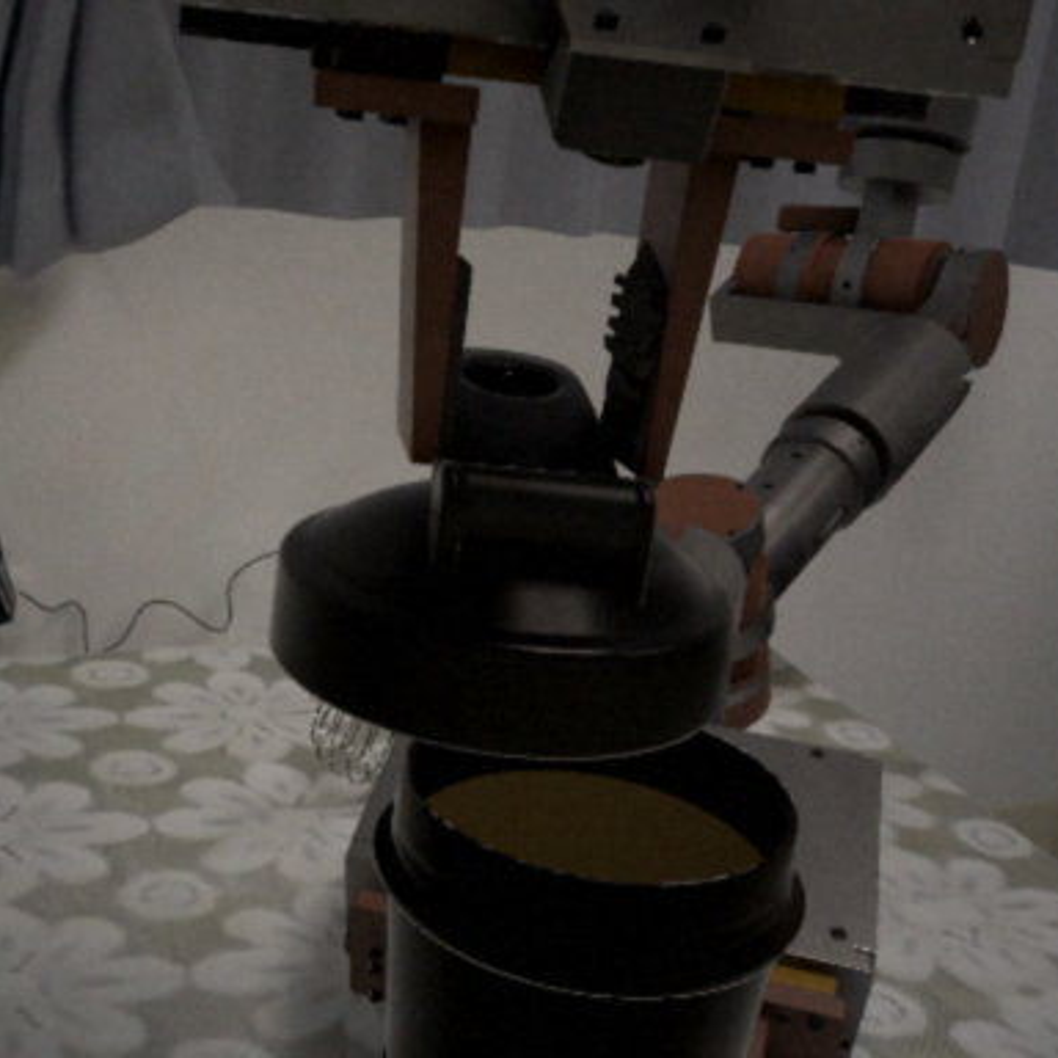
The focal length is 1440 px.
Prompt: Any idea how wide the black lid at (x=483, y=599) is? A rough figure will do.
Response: 0.07 meters.

